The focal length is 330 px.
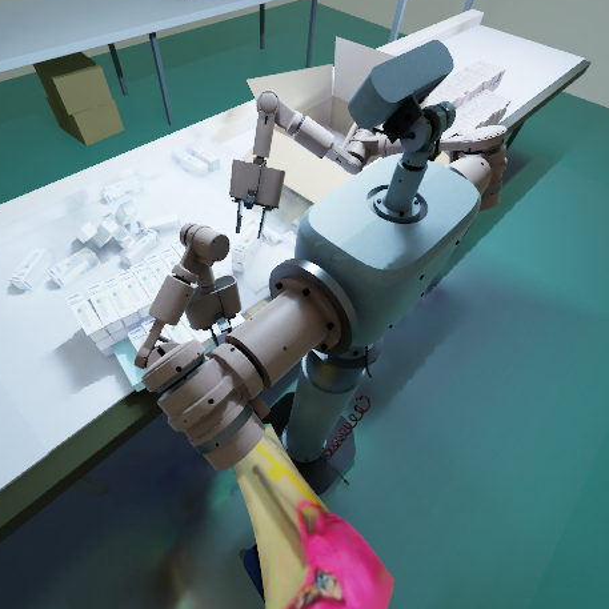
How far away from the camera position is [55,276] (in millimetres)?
1056

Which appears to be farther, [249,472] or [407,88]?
[249,472]

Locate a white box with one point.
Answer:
(27,279)

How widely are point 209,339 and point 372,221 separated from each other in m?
0.607

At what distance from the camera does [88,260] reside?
1.129 m

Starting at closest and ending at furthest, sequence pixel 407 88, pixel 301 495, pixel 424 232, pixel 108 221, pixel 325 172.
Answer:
1. pixel 407 88
2. pixel 424 232
3. pixel 301 495
4. pixel 108 221
5. pixel 325 172

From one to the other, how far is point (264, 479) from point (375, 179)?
2.893ft

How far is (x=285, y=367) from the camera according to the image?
440mm

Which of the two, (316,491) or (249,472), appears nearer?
(249,472)

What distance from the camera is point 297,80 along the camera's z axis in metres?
1.468

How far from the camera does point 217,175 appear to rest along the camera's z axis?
1.549 meters

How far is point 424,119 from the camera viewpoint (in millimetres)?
420

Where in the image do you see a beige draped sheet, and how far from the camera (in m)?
(283, 533), 0.896 m

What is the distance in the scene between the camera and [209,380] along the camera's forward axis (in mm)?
380

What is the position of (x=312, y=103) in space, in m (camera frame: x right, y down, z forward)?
(0.022, -0.818, 1.496)

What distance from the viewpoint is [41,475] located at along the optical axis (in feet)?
2.431

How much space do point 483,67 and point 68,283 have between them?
7.701 feet

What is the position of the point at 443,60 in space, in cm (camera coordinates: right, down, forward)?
(16.3, -28.8, 45.4)

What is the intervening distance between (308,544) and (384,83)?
1046mm
